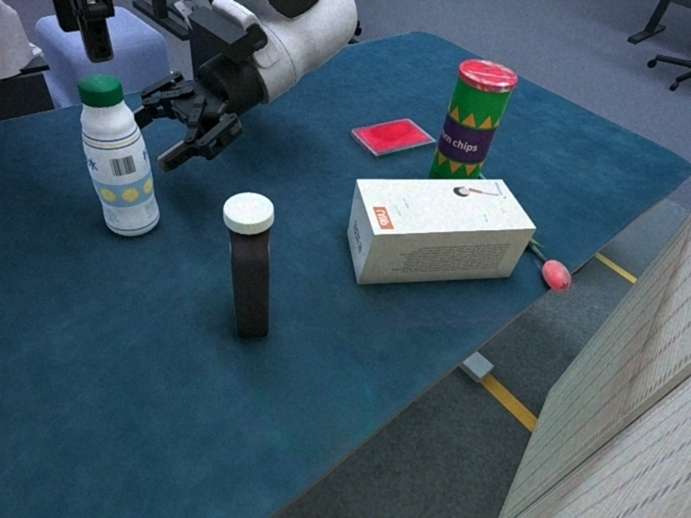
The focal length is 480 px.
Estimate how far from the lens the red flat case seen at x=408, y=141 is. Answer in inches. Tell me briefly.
Depth: 33 inches.
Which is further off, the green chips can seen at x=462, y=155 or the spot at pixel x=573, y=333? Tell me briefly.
the spot at pixel x=573, y=333
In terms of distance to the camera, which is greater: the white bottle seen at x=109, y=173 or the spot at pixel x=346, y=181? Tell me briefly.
I'd go with the spot at pixel x=346, y=181.
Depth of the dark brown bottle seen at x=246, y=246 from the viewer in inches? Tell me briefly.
Roughly 17 inches.
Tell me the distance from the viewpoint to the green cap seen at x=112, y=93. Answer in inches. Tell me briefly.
Somewhere near 19 inches.
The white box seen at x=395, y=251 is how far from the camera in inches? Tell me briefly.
22 inches from the camera.
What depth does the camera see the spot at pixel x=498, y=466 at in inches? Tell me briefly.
I'd estimate 48 inches.
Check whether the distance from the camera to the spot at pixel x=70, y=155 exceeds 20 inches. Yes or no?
Yes.
